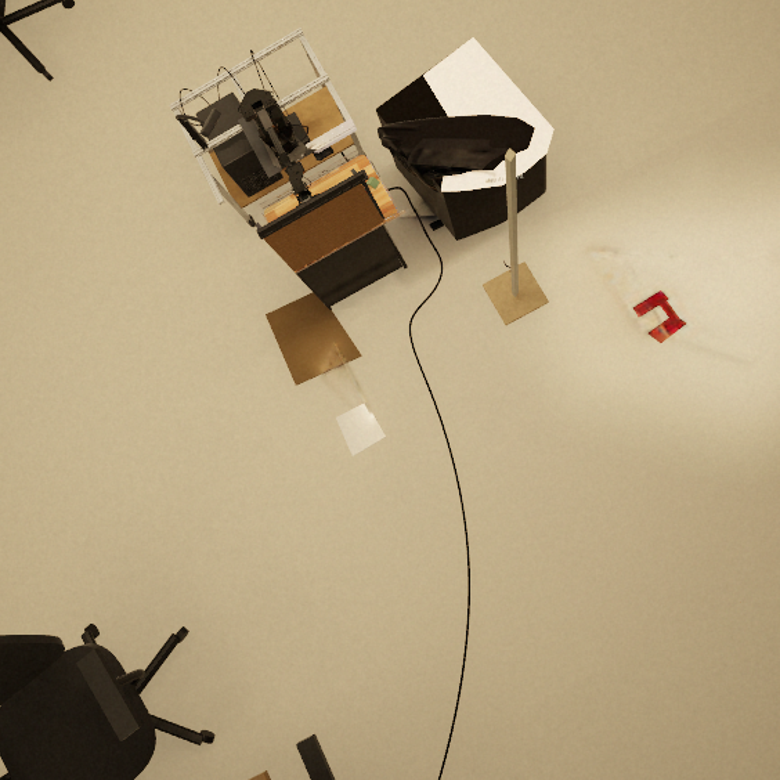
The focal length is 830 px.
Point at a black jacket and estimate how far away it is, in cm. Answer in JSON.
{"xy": [444, 144], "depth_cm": 273.3}
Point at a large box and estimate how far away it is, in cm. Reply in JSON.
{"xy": [457, 82], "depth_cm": 281.1}
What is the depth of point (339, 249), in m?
2.750
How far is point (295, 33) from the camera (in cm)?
292.2
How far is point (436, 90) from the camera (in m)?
2.821
